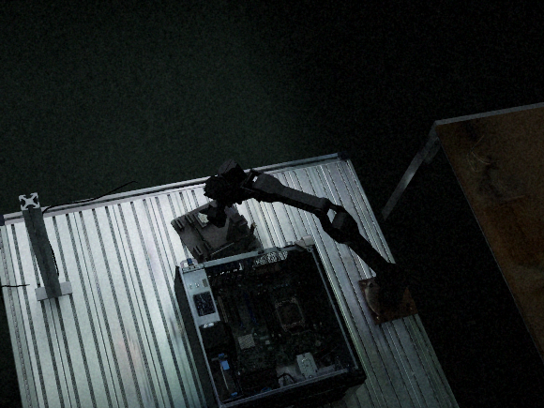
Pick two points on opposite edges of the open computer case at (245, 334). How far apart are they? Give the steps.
Actual size ≈ 43.8 cm
Endpoints: (191, 351), (339, 306)
Size in the image = √((339 − 191)² + (351 − 306)²) = 155 px
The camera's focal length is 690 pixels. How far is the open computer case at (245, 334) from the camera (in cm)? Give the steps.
Distance from the camera = focal length × actual size ÷ size in the image = 690 × 43.8 ÷ 155 = 195.0 cm
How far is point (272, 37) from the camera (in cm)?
380.0
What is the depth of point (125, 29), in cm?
361.9
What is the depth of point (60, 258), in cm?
205.9
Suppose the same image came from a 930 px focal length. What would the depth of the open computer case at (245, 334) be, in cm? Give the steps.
Distance from the camera = focal length × actual size ÷ size in the image = 930 × 43.8 ÷ 155 = 262.8 cm
